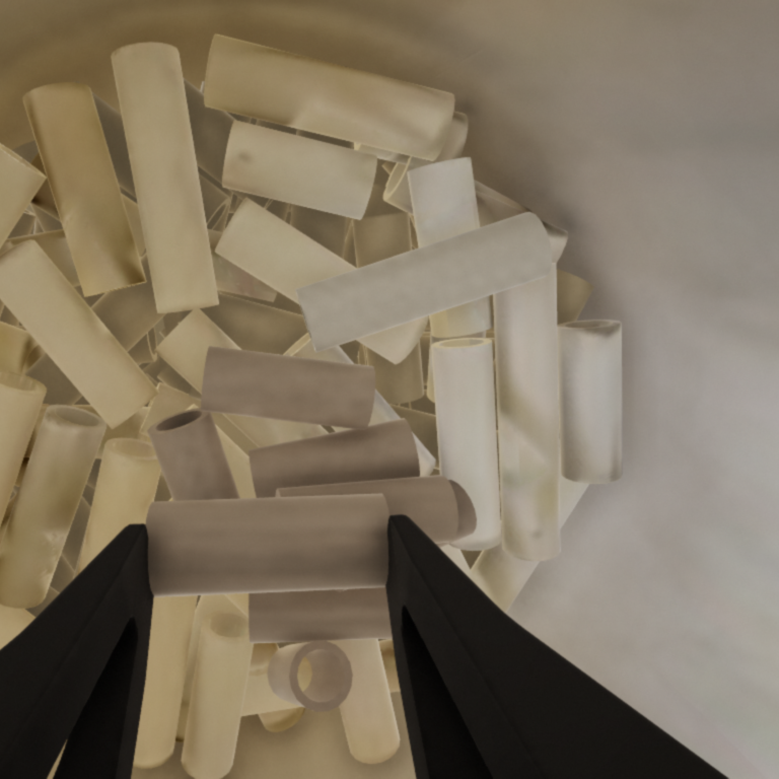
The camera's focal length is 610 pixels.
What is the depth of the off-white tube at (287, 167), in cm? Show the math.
Real span ≈ 3.8 cm
Endpoints: (226, 152), (372, 189)
Span in the image = √((372 - 226)² + (189 - 152)²) = 151 px
Depth = focal length × real span / span in the image = 610 × 3.8 / 151 = 15.4 cm
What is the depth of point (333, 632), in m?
0.167
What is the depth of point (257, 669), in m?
0.209
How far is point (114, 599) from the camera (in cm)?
8.4
